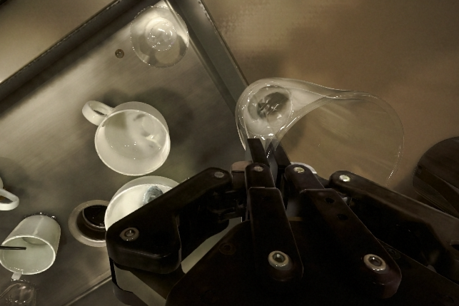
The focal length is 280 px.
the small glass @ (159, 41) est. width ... 7.5 centimeters
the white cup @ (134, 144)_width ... 11.0 centimeters
